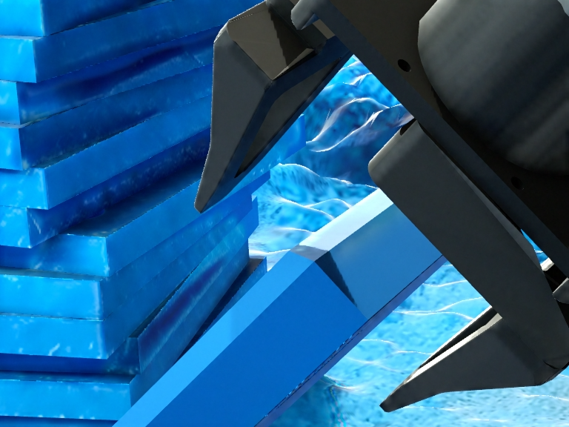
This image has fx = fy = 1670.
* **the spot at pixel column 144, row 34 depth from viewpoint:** 1.28 m.
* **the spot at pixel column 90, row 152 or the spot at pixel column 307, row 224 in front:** The spot at pixel column 90, row 152.
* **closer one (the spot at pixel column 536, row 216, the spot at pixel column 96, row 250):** The spot at pixel column 536, row 216.
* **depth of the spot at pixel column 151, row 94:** 1.33 m.
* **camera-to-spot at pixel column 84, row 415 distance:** 1.31 m.
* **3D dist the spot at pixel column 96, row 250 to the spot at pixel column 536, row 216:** 0.87 m.
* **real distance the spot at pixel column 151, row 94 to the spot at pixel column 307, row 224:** 0.73 m.
